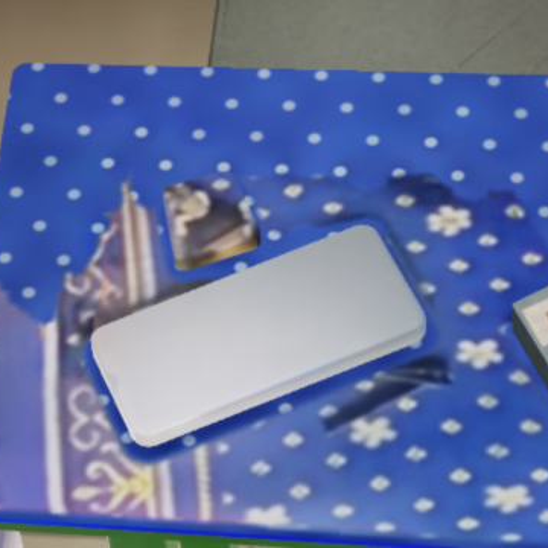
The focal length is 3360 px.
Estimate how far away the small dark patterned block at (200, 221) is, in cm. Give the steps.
Physical size ≈ 4.2 cm
Opposite edges: (169, 230), (249, 208)
Size in pixels = √((249 - 169)² + (230 - 208)²) = 83 px
Distance = focal length · physical size / size in pixels = 3360 · 4.2 / 83 = 170.0 cm
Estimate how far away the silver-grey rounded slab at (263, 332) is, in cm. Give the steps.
Physical size ≈ 15.7 cm
Opposite edges: (111, 392), (403, 277)
Size in pixels = √((403 - 111)² + (392 - 277)²) = 314 px
Distance = focal length · physical size / size in pixels = 3360 · 15.7 / 314 = 168.0 cm
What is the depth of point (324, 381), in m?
1.639
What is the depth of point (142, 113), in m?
1.748
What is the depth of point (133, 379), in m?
1.636
